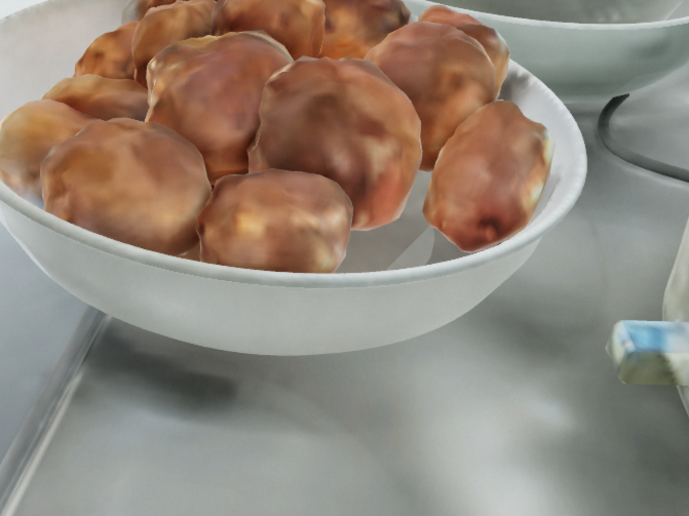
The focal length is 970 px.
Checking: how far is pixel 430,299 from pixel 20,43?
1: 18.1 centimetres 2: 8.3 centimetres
1
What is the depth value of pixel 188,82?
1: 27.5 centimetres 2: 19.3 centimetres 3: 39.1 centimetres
1
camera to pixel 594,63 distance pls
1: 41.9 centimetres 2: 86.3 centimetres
1
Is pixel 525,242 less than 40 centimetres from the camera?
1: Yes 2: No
1
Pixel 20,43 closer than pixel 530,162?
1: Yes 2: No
2
